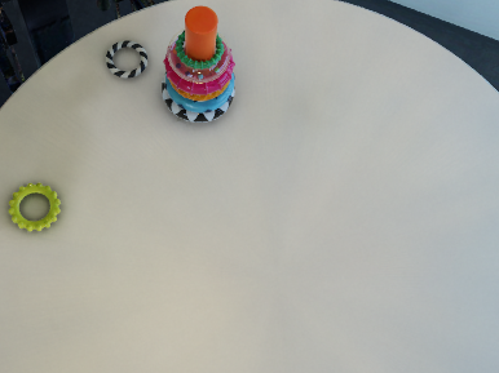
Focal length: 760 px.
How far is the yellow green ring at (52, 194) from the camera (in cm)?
100.3
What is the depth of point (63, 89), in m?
1.096
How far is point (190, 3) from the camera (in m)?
1.163
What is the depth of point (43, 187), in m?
1.036
